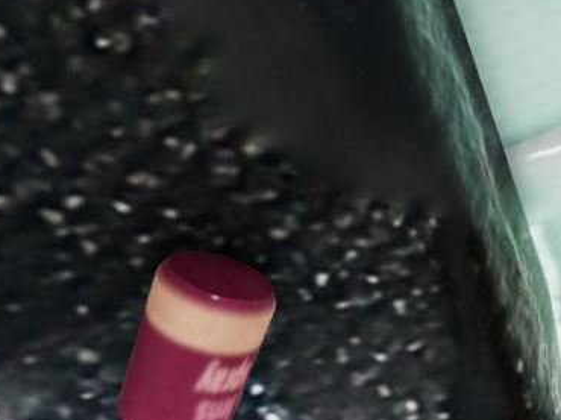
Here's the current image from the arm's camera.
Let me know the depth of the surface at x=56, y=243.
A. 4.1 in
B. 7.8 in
B. 7.8 in
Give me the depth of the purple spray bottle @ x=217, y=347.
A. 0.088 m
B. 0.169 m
B. 0.169 m
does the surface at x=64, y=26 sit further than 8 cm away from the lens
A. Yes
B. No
A. Yes
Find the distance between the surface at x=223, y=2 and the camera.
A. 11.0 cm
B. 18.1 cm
B. 18.1 cm
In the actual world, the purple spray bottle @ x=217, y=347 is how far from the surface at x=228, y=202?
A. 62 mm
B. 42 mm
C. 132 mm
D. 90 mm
B. 42 mm
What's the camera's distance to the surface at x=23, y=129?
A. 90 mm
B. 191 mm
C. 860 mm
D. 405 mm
B. 191 mm
